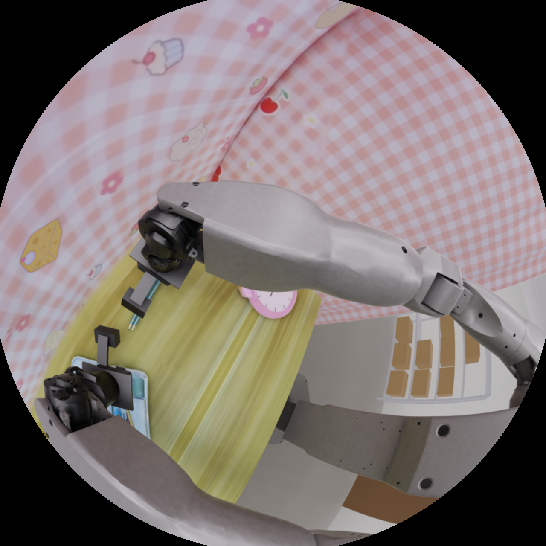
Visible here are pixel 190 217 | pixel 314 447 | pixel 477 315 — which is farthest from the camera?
pixel 314 447

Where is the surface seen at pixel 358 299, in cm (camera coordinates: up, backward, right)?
(-3.2, -21.7, 10.3)

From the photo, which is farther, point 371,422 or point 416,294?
point 371,422

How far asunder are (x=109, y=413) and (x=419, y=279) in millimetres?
428

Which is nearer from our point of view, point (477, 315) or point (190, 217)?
point (190, 217)

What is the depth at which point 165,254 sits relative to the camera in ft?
0.59

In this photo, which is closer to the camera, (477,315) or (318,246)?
(318,246)

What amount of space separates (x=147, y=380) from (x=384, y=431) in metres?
0.57

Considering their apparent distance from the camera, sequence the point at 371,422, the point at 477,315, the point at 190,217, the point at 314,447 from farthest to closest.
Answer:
1. the point at 314,447
2. the point at 371,422
3. the point at 477,315
4. the point at 190,217

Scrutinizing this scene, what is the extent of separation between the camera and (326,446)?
38.2 cm

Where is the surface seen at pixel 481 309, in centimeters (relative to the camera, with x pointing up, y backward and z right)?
(-7.4, -21.9, 41.8)

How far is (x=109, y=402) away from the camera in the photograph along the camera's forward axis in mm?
160

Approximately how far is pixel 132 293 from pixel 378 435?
61.4 centimetres

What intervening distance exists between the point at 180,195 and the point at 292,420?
713 millimetres

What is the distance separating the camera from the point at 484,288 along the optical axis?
0.22 metres

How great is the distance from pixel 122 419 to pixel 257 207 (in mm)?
279

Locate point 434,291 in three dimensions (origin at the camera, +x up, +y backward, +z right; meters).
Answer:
(-0.031, -0.240, 0.265)

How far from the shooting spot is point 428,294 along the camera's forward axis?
249 mm

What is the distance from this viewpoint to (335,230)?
0.616 ft

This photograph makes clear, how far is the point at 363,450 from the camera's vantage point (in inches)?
12.09

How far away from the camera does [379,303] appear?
0.721 feet

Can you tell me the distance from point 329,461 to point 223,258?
1.955 ft

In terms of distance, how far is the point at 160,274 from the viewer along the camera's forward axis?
0.27 meters
